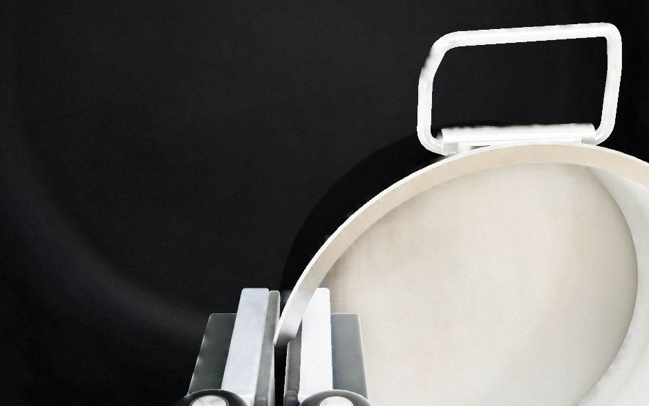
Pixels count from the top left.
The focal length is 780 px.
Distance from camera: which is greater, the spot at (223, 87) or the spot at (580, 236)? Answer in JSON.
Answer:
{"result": "spot at (223, 87)"}
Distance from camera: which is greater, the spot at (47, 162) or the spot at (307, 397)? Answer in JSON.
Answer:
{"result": "spot at (47, 162)"}
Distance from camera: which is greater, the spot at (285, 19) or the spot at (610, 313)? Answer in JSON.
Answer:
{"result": "spot at (285, 19)"}
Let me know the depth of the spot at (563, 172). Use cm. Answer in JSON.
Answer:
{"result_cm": 16.5}
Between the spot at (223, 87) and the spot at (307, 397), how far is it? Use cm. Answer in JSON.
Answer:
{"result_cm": 17.2}
